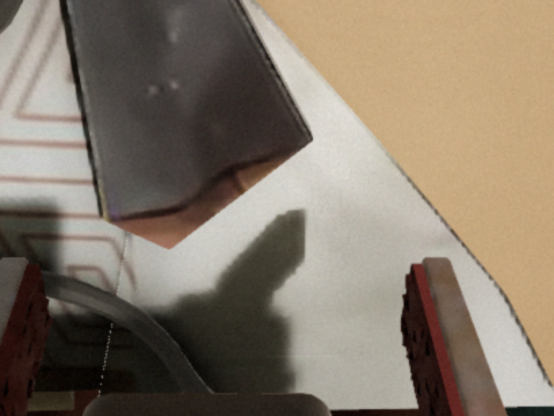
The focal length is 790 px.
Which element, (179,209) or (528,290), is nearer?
(179,209)

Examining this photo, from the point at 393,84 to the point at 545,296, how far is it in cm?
9.2

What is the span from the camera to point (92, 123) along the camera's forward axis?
182 millimetres

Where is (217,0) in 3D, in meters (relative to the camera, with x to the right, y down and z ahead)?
(-0.013, -0.044, 0.167)

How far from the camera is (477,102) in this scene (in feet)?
0.65

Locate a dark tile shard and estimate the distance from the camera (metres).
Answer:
[153, 49], 0.172 metres

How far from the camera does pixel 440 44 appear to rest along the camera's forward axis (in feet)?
0.61

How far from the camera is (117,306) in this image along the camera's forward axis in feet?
0.71

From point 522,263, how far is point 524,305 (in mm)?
18

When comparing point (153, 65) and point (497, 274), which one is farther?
point (497, 274)

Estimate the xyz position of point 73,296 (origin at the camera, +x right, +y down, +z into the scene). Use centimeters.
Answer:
(-5.5, 2.4, 21.0)

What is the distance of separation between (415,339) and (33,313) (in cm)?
7.1

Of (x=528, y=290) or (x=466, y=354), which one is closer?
(x=466, y=354)

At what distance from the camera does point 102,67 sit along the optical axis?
17.3 cm

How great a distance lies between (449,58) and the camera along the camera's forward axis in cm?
18.9

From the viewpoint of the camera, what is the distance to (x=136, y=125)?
7.22 inches

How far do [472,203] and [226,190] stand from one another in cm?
6.8

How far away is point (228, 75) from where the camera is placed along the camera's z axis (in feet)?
0.58
